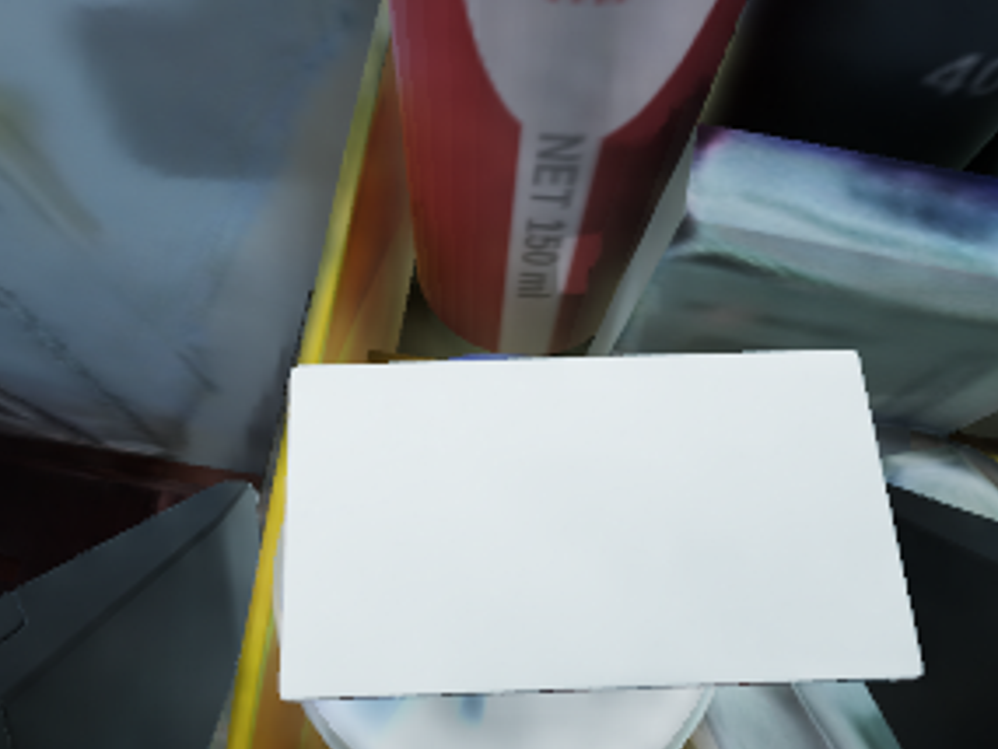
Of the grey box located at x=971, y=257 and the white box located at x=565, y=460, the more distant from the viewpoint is the grey box.
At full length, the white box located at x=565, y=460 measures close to 4 cm.
